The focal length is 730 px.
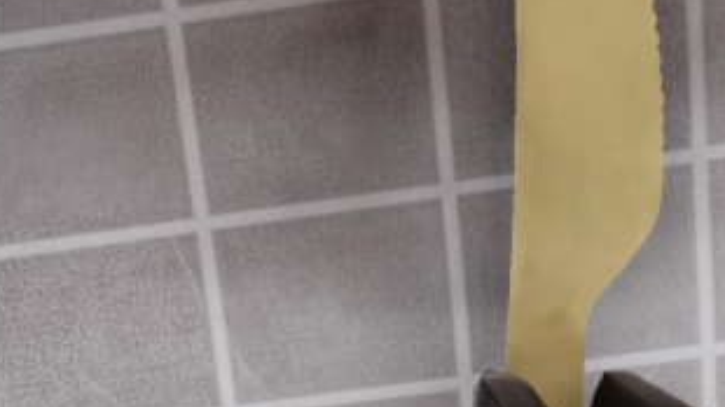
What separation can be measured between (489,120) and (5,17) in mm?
92

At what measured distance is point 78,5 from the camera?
0.428ft

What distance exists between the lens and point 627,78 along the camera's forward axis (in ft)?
0.393

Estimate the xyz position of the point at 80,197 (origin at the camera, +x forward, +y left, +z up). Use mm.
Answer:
(133, 54, 1)

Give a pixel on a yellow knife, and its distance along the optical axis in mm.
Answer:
(609, 33), 119 mm

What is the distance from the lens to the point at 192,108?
0.136 m

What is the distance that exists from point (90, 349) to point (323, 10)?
7.9cm

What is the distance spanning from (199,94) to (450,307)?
0.209ft

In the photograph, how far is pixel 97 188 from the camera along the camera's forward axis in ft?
0.438

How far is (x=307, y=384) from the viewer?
14.4 cm

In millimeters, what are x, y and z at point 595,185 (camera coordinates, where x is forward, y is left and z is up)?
(121, -34, 2)

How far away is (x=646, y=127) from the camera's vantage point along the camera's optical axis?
0.397 feet

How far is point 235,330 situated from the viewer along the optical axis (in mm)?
141

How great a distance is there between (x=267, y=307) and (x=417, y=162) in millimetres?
40

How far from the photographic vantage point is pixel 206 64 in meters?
0.136
